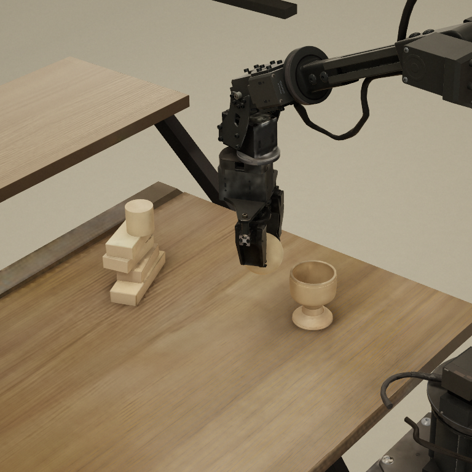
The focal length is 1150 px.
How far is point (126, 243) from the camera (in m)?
1.20
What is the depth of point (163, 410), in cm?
105.4
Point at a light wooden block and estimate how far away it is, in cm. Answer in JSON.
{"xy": [107, 263], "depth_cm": 120.6}
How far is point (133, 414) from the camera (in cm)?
105.0
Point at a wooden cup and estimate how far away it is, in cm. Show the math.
Pixel: (318, 286)
Edge pixels: (313, 260), (313, 330)
Size in the image = 330 - 260 = 70 px
True size ~ 7.1 cm
Distance from the camera = focal length * true size / size in the image = 1150 * 7.1 / 70 = 116.6 cm
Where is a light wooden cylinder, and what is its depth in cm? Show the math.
Pixel: (142, 216)
Edge pixels: (138, 199), (140, 236)
Size in the image = sqrt((140 - 138)**2 + (236 - 199)**2) = 37 px
True size ~ 4.0 cm
Distance from the camera = focal length * true size / size in the image = 1150 * 4.0 / 37 = 124.3 cm
